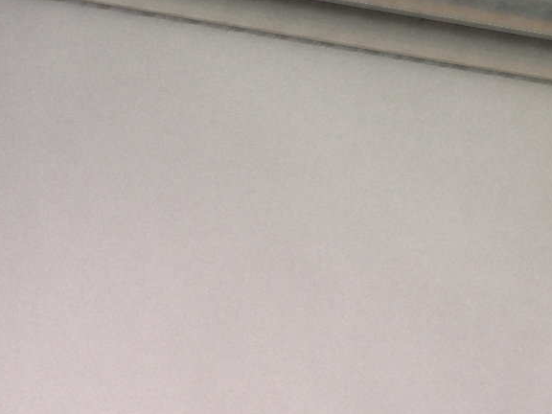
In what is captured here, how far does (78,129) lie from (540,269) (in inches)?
2.82

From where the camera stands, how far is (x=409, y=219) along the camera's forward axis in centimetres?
41.8

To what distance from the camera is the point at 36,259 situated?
41.4cm

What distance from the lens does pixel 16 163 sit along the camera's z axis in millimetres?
418

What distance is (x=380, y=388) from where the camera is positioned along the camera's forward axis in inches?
16.19

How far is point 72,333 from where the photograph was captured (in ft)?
1.350

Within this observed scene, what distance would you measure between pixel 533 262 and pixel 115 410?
6.6cm

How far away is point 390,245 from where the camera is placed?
1.368 feet

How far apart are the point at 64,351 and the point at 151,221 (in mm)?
23

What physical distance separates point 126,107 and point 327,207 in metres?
0.034

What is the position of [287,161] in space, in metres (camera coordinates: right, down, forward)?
(0.002, -0.007, 0.420)

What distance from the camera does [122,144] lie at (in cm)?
42.0

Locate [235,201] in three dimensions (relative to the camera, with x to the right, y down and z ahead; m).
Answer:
(-0.006, -0.001, 0.418)

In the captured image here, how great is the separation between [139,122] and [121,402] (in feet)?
0.139

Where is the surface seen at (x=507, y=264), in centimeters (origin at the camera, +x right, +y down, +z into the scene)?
(3.4, 0.9, 41.7)

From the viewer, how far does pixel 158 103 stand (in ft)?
1.383

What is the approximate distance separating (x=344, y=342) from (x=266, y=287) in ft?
0.046

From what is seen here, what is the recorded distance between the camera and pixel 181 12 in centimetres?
42.3
